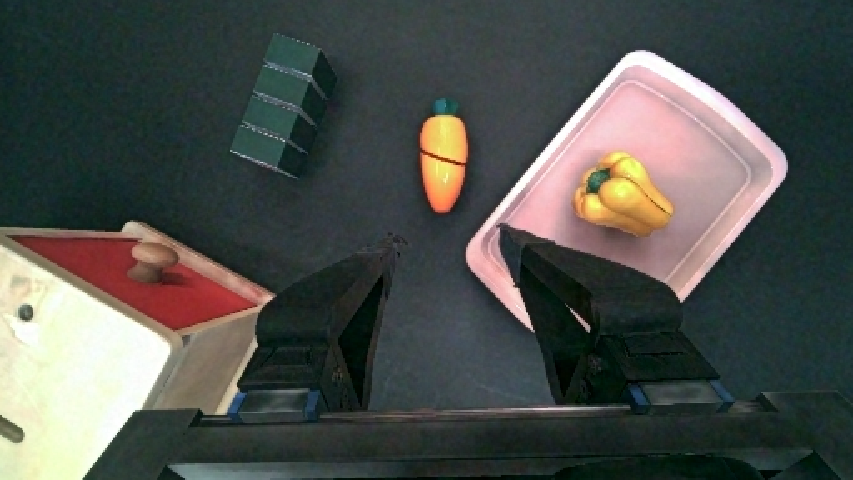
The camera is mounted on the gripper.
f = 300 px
Prompt: Is the dark green block at x=260, y=145 positioned less than 20 cm from the arm's fingertips?
Response: Yes.

Prompt: How far does the TCP still need to travel forward to reach the level of the green block at x=307, y=94? Roughly is fine.
Response: 12 cm.

Prompt: How far is the yellow pepper at x=633, y=169 laterally from where the fingertips are? Roughly is fine.
Response: 12 cm to the right.

Prompt: For the green block at x=307, y=94, what's the left/right correction for the gripper? Roughly is fine.
Response: 10 cm to the left.

Prompt: left or right to line up w/ the surface at x=777, y=45?
Response: Right.

